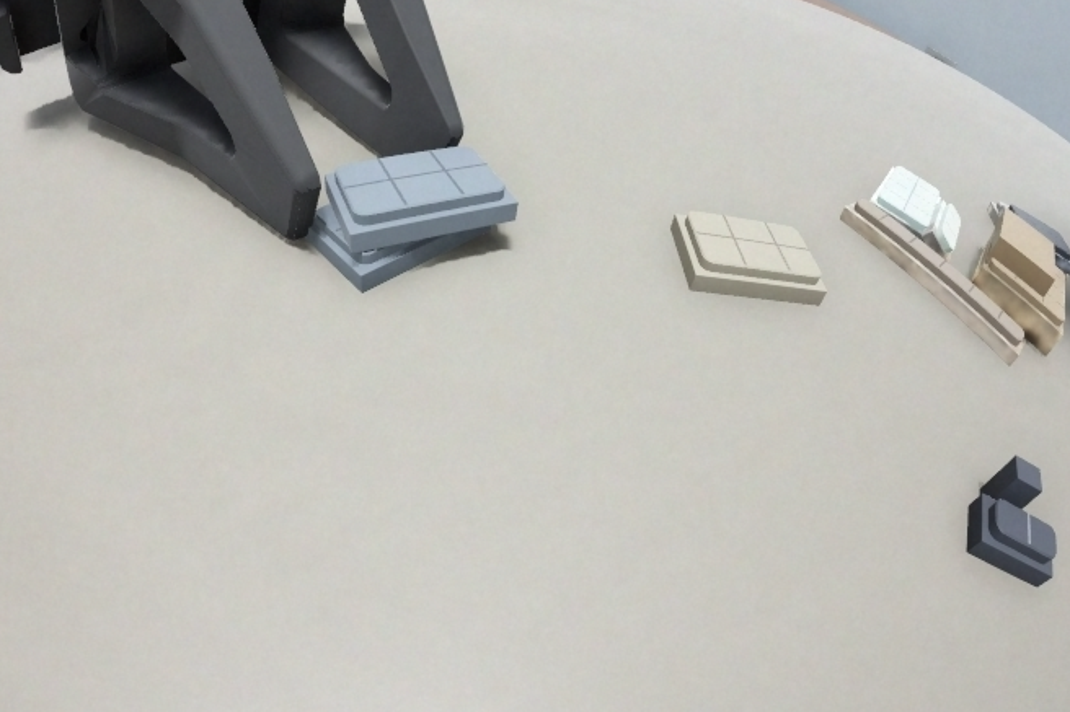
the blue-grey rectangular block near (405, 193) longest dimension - 2.3 centimeters
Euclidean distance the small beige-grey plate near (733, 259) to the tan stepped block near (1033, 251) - 7.9 centimeters
